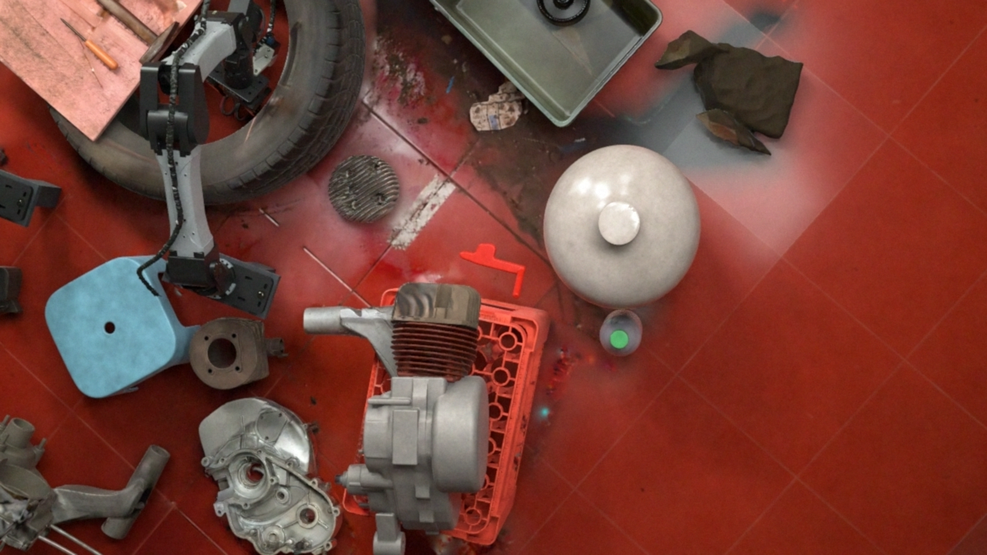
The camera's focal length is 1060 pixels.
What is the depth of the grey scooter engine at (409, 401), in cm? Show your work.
Physical size ~ 39.3 cm
Edge pixels: (390, 305), (436, 534)
Size in the image = sqrt((436 - 390)**2 + (534 - 305)**2) = 234 px
Distance = focal length * physical size / size in the image = 1060 * 39.3 / 234 = 178.0 cm
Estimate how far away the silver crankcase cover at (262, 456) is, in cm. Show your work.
Physical size ~ 32.3 cm
Edge pixels: (243, 398), (293, 552)
Size in the image = sqrt((293 - 243)**2 + (552 - 398)**2) = 162 px
Distance = focal length * physical size / size in the image = 1060 * 32.3 / 162 = 211.3 cm
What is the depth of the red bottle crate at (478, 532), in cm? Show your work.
Physical size ~ 43.1 cm
Edge pixels: (472, 542), (516, 305)
Size in the image = sqrt((516 - 472)**2 + (542 - 305)**2) = 241 px
Distance = focal length * physical size / size in the image = 1060 * 43.1 / 241 = 189.6 cm
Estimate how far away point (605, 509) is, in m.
2.09
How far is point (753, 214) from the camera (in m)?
2.03
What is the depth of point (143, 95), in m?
1.68
